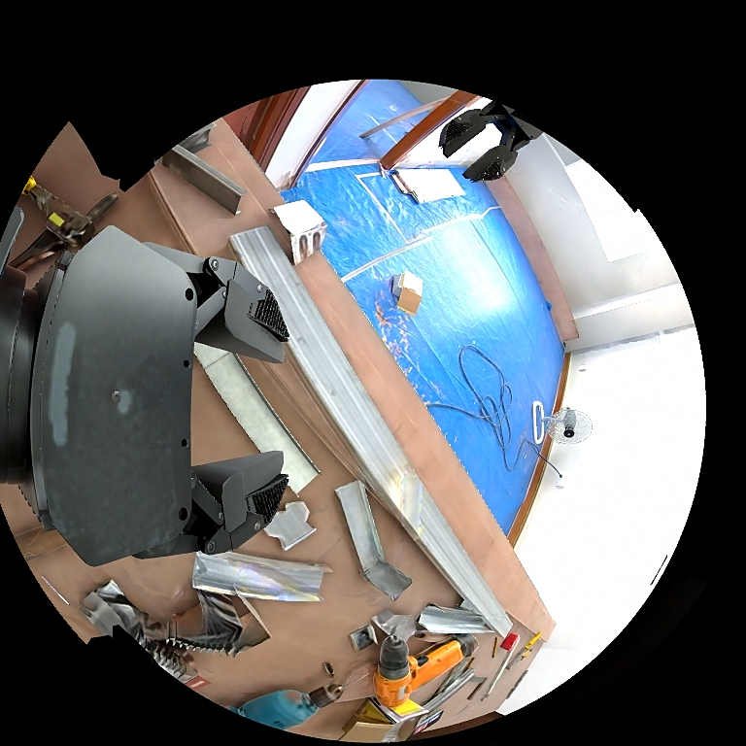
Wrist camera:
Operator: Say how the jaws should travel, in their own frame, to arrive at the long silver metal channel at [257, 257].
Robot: Left: 5.1 centimeters, up: 14.5 centimeters, forward: 1.9 centimeters.
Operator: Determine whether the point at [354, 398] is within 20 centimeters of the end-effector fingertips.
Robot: Yes.
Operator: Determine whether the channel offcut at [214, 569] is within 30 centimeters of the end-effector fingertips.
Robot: Yes.
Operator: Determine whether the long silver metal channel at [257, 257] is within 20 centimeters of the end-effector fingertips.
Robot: Yes.
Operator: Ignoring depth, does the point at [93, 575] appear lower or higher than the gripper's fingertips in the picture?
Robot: Lower.
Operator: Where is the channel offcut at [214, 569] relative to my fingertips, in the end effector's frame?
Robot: Left: 9.7 centimeters, down: 17.4 centimeters, forward: 0.7 centimeters.
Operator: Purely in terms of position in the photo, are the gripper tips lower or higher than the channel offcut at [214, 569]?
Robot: Higher.
